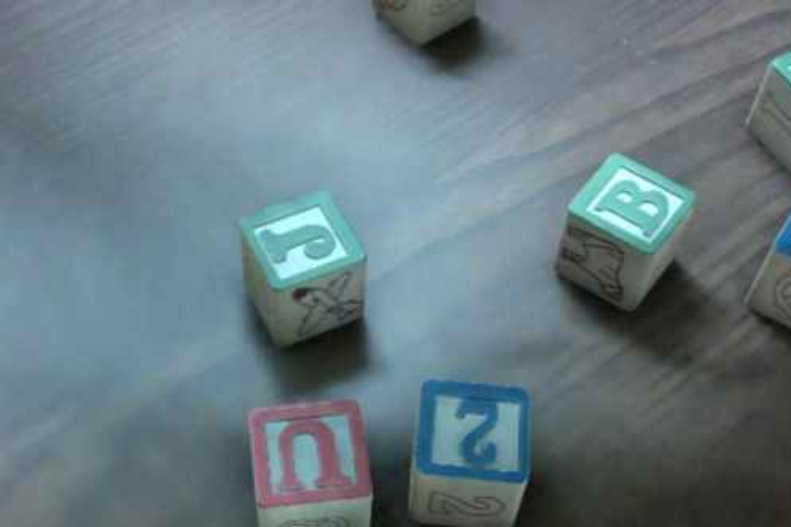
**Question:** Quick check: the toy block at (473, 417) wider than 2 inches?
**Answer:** No

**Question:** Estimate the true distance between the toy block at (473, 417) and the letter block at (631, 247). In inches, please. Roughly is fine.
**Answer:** 3 inches

